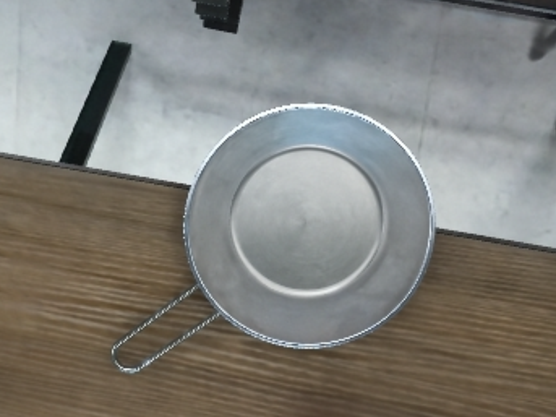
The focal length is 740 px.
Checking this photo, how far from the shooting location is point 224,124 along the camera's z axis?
1.12m

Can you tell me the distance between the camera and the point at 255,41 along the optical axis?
3.598ft

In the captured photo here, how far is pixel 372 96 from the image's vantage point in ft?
3.63

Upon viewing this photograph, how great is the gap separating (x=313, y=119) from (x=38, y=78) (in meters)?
0.82

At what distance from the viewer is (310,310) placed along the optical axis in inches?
17.04

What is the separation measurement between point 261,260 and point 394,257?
76 millimetres

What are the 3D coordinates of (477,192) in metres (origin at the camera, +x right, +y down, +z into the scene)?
(0.296, -0.024, 1.130)

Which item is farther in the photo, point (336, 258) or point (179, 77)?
point (179, 77)

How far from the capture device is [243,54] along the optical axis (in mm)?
1101

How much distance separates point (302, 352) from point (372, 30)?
73.6 centimetres

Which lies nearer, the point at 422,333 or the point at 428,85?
the point at 422,333

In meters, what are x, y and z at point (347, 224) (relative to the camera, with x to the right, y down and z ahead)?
(0.040, 0.009, 0.431)

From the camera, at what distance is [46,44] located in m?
1.10

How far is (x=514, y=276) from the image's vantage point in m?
0.44

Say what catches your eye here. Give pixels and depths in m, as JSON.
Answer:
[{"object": "silver pan", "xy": [316, 216], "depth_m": 0.430}]

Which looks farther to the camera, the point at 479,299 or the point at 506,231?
the point at 506,231

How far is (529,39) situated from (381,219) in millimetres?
758

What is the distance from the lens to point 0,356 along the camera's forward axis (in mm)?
448
